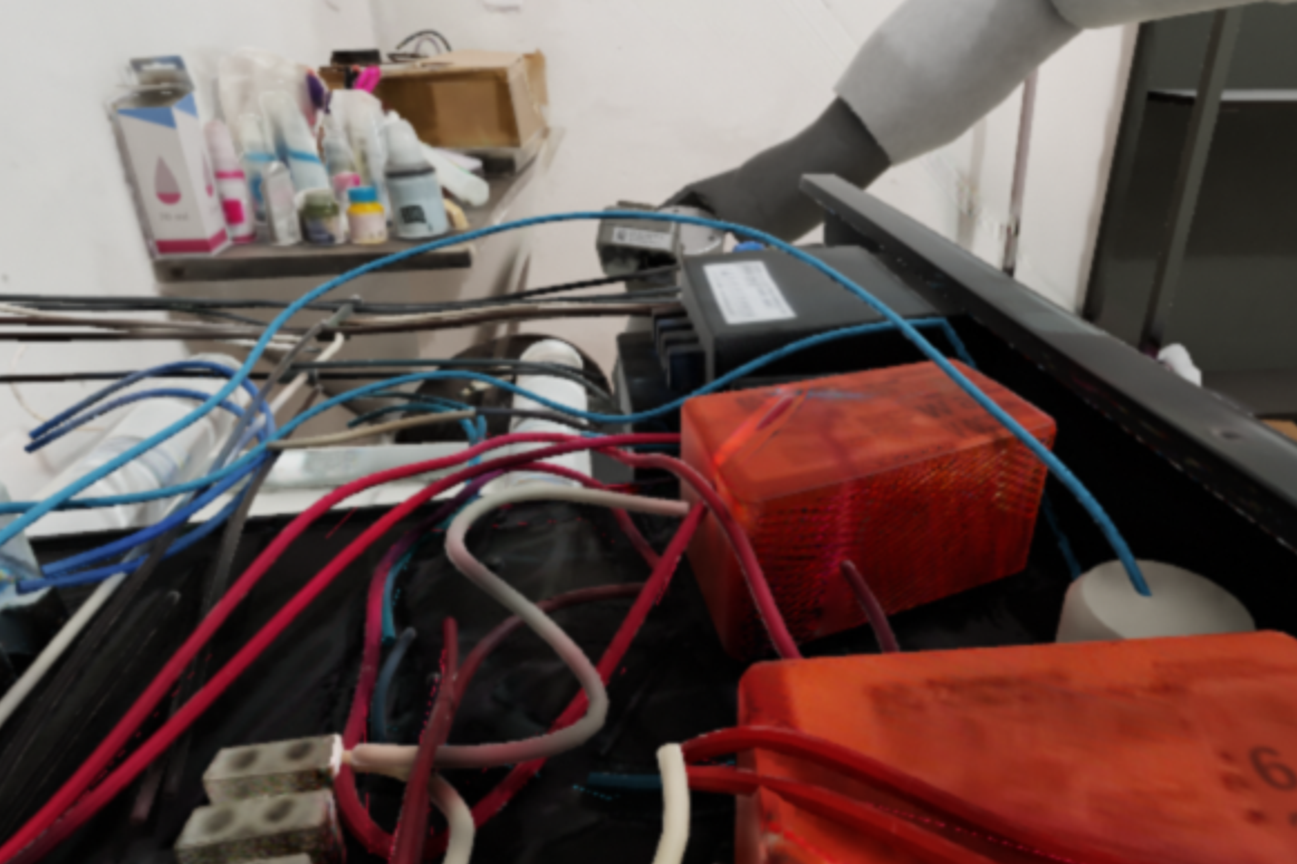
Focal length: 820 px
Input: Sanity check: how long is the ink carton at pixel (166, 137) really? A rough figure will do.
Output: About 17cm
